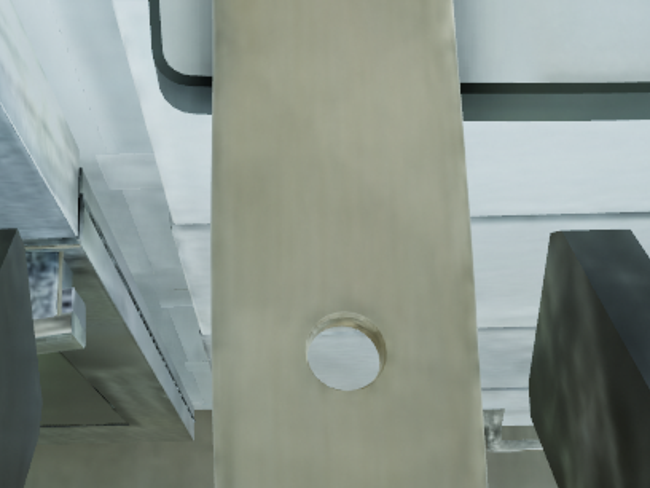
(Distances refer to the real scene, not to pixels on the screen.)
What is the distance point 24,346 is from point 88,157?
0.913 feet

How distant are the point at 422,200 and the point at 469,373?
0.018m

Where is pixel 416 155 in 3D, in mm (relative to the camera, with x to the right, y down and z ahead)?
(9, -9, 118)

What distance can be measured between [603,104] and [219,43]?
0.149ft

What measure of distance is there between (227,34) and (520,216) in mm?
281

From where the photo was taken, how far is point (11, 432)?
9.5 cm

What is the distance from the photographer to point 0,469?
0.299 feet

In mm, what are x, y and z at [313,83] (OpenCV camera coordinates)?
(-1, -17, 120)

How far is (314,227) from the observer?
11.6cm

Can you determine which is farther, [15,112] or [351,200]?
[15,112]

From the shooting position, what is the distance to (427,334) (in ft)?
0.370

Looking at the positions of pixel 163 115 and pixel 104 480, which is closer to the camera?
pixel 163 115

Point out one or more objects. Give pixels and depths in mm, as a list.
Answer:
- wooden spatula (370, 219): 116 mm

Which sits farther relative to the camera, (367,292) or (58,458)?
(58,458)

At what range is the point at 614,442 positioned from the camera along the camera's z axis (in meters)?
0.087

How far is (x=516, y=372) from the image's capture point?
69.5 cm

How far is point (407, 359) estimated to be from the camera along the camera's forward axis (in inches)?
4.42

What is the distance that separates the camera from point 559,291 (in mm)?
99
